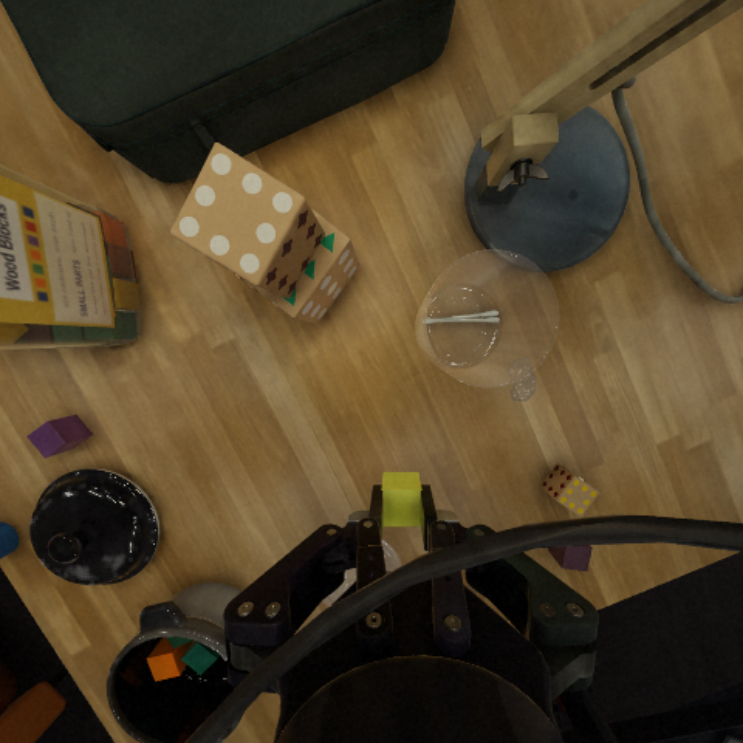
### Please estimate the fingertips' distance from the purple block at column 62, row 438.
Approx. 31.7 cm.

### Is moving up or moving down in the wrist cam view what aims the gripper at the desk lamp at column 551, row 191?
Up.

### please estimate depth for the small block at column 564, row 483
Approx. 27.5 cm.

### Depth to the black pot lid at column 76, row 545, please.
Approx. 26.5 cm.

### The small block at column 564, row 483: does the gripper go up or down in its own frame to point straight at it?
Down.

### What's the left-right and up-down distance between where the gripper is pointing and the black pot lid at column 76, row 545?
Left: 29.3 cm / down: 7.7 cm.

